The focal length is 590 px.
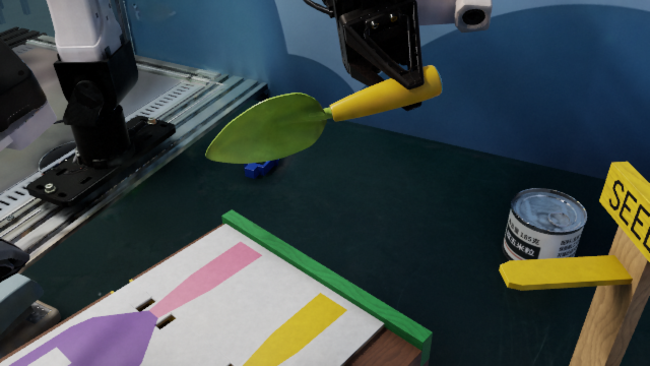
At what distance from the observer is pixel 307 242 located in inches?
25.44

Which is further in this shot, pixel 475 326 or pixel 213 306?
pixel 475 326

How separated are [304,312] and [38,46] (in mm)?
941

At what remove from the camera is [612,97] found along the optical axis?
0.746m

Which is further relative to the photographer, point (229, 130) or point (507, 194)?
point (507, 194)

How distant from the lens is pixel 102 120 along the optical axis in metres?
0.704

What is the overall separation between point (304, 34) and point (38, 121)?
65.0 cm

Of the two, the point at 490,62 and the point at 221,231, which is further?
the point at 490,62

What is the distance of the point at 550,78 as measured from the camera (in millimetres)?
769

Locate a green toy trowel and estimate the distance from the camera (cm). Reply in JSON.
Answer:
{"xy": [265, 129], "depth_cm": 50.2}

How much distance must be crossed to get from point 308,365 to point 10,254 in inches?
7.89

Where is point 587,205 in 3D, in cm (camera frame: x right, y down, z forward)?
(31.2, 2.7, 69.6)

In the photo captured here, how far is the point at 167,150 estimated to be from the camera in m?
0.825

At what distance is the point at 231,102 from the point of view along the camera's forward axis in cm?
94.4

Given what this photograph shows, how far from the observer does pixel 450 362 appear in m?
0.513

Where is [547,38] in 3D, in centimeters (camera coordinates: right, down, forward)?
(28.3, -18.4, 74.4)

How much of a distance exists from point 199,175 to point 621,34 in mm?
547

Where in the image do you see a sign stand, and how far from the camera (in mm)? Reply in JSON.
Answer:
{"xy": [626, 263], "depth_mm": 329}

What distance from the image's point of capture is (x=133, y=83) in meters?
0.709
